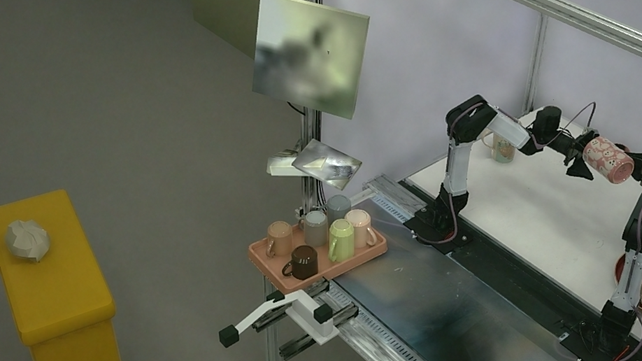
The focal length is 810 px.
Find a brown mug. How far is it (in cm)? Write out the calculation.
Position in the image: (308, 268)
Opposite edges: (298, 279), (306, 245)
Apparent span = √((306 - 298)² + (279 - 245)²) = 35 px
Actual span ≈ 9.8 cm
Depth = focal length · actual span / apparent span = 810 · 9.8 / 35 = 226.8 cm
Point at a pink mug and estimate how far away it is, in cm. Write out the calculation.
Position in the image: (610, 155)
Opposite edges: (590, 141), (630, 174)
Apparent span = √((630 - 590)² + (174 - 141)²) = 52 px
Actual span ≈ 14.1 cm
Depth = focal length · actual span / apparent span = 810 · 14.1 / 52 = 219.6 cm
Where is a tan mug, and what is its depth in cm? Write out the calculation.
Position in the image: (278, 231)
Opposite edges: (279, 221), (279, 256)
Apparent span = 256 - 221 = 35 px
Actual span ≈ 10.3 cm
Depth = focal length · actual span / apparent span = 810 · 10.3 / 35 = 238.4 cm
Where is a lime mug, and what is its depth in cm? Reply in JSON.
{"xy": [346, 231], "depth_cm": 227.9}
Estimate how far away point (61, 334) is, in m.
2.300
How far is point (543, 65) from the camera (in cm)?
301.0
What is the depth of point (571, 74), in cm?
292.5
